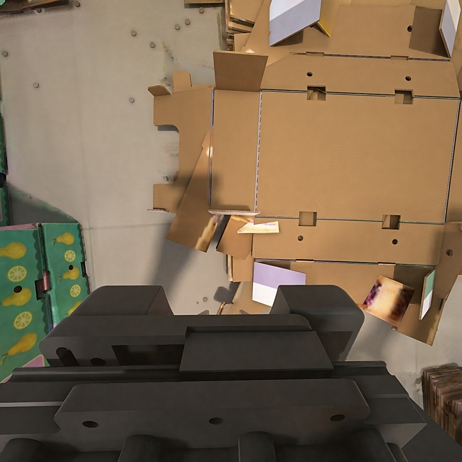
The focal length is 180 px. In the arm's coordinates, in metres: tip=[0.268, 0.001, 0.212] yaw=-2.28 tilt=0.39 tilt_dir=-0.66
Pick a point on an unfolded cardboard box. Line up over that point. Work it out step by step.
Unfolded cardboard box: at (393, 168)
Where the gripper would land: (227, 258)
Gap right in the picture: about 0.337 m
Gap up in the picture: about 0.193 m
Picture right, in the arm's axes = (cos(yaw), sin(yaw)) = (cos(-2.28), sin(-2.28)) = (-0.651, -0.759)
Picture up, in the arm's axes = (-sin(yaw), cos(yaw)) = (0.759, -0.651)
Move = gap right * picture right + gap up * picture up = 0.337 * (-0.651, -0.759) + 0.193 * (0.759, -0.651) = (-0.073, -0.381) m
New position = tip + move = (0.268, 0.001) + (-0.073, -0.381) = (0.195, -0.380) m
Length of the move = sqrt((-0.073)^2 + (-0.381)^2) = 0.388 m
Lined up before the move (within 0.02 m)? 0.388 >= 0.02, so no
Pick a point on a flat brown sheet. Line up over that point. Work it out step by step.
Flat brown sheet: at (385, 305)
Where the gripper would land: (227, 258)
Gap right in the picture: about 0.324 m
Gap up in the picture: about -0.088 m
Picture right, in the arm's axes = (cos(yaw), sin(yaw)) = (cos(-2.28), sin(-2.28)) = (-0.651, -0.759)
Picture up, in the arm's axes = (-sin(yaw), cos(yaw)) = (0.759, -0.651)
Move = gap right * picture right + gap up * picture up = 0.324 * (-0.651, -0.759) + (-0.088) * (0.759, -0.651) = (-0.278, -0.189) m
New position = tip + move = (0.268, 0.001) + (-0.278, -0.189) = (-0.010, -0.188) m
Length of the move = sqrt((-0.278)^2 + (-0.189)^2) = 0.336 m
Lined up before the move (within 0.02 m)? 0.336 >= 0.02, so no
